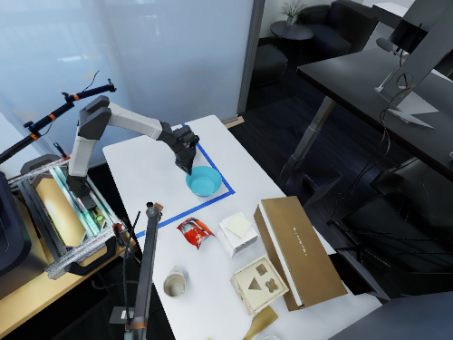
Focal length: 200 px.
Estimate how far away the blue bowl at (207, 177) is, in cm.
98.8
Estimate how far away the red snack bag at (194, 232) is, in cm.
84.3
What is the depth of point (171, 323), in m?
0.72
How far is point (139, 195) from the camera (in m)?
1.01
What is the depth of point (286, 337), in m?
0.73
